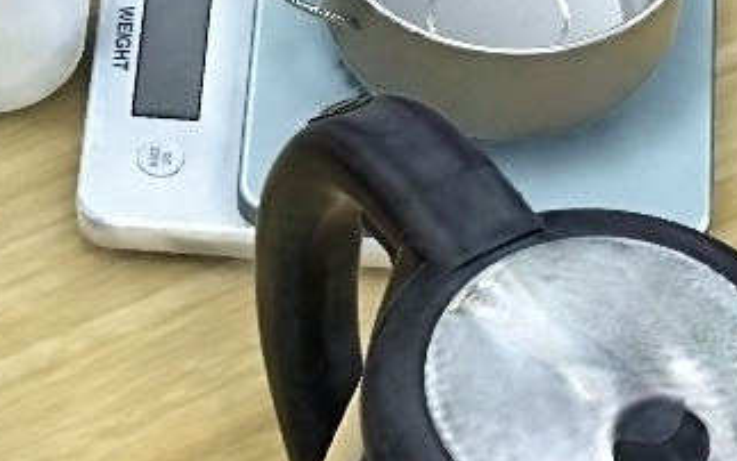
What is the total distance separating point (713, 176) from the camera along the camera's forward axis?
1473mm

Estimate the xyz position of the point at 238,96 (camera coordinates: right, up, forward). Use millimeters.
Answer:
(-41, 43, 1497)

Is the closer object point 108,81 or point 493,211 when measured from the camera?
point 493,211

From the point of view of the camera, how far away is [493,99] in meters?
1.448

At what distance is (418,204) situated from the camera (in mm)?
1203

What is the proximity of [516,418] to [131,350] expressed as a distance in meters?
0.319

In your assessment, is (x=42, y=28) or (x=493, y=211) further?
(x=42, y=28)

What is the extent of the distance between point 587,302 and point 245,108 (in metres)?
0.321

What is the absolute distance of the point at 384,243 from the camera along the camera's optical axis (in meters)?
1.223

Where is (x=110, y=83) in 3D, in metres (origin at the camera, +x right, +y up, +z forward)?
(-0.082, 0.047, 1.498)

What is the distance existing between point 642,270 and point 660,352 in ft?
0.093

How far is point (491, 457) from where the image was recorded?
3.783 feet

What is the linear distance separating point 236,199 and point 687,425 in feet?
1.116

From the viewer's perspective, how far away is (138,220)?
146.6 centimetres

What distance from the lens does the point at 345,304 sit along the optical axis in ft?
4.349

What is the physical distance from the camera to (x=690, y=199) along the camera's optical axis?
146.5 cm

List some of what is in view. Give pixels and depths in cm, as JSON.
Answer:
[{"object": "glass kettle", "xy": [603, 395], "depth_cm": 116.1}]
